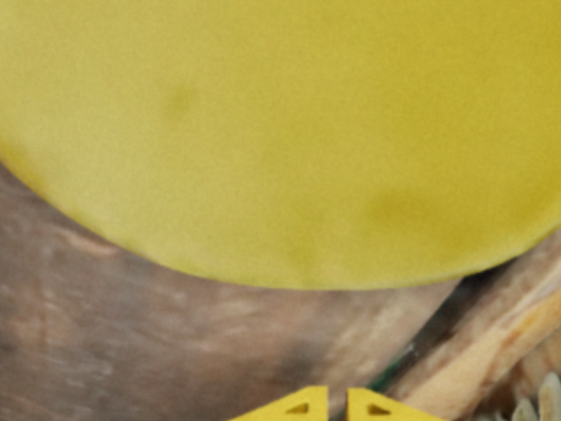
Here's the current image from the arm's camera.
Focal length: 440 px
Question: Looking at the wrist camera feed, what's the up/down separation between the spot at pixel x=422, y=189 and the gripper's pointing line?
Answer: Up by 5 cm

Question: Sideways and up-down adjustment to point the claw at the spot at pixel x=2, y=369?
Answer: Left by 13 cm, then down by 3 cm

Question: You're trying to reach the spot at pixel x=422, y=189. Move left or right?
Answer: Right

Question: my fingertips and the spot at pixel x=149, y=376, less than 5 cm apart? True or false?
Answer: False

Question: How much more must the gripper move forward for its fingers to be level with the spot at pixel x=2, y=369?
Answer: Approximately 2 cm

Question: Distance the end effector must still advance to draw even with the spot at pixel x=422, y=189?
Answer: Approximately 2 cm

